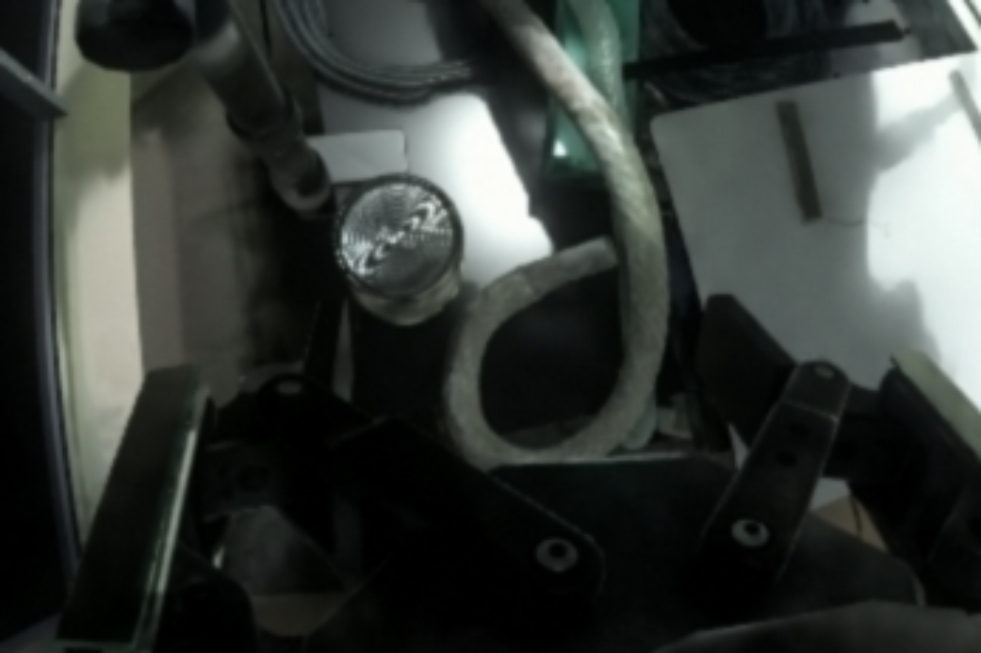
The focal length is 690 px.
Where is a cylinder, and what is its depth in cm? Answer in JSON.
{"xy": [394, 244], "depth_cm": 28.9}
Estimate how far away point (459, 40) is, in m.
0.376
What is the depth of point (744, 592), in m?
0.070
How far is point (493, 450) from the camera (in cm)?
32.1
